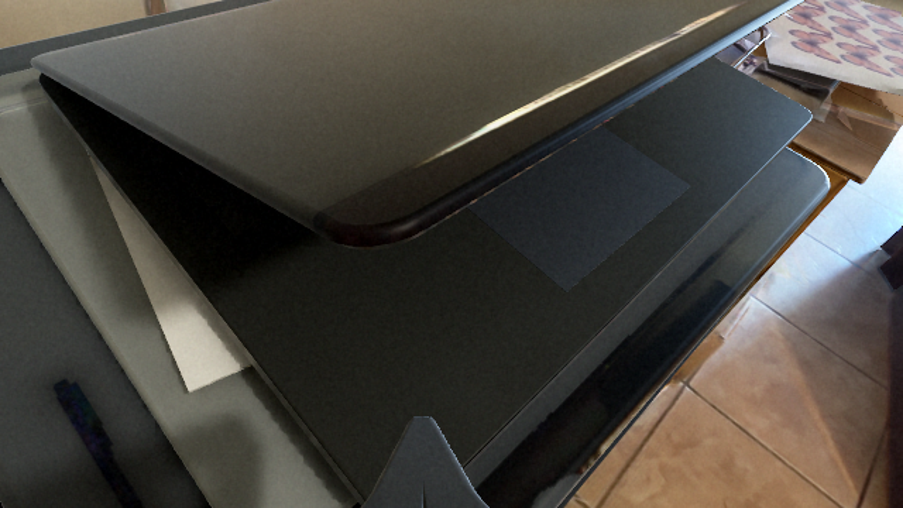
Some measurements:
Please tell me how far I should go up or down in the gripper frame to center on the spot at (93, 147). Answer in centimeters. Up 2.8 centimeters.
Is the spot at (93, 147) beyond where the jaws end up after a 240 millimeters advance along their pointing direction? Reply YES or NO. NO.
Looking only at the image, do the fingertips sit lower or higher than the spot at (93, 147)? Lower.
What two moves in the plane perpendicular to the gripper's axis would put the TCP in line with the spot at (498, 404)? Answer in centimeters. Right 2.4 centimeters and down 3.7 centimeters.
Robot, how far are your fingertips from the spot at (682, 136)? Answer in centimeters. 25.5 centimeters.
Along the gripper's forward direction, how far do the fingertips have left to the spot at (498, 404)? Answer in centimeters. 5.6 centimeters.
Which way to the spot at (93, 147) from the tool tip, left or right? Left.
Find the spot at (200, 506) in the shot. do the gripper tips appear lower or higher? Higher.
